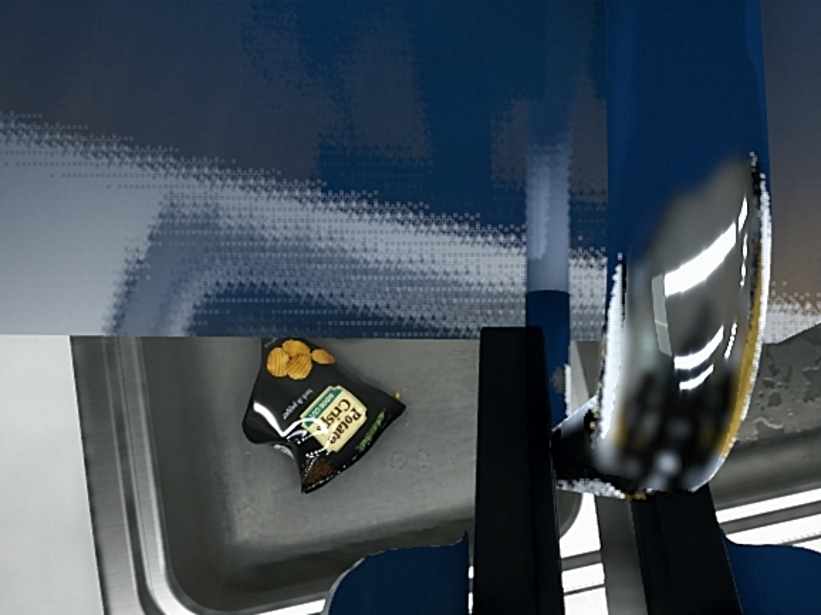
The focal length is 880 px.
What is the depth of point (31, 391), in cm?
76.0
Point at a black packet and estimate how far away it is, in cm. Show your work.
Pixel: (316, 406)
Endpoints: (259, 365), (362, 457)
Apparent size = √((362 - 259)² + (457 - 365)²) = 138 px
True size ≈ 13.3 cm
Distance from the camera = focal length × true size / apparent size = 880 × 13.3 / 138 = 84.8 cm
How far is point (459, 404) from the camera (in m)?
0.884
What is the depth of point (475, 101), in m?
0.070
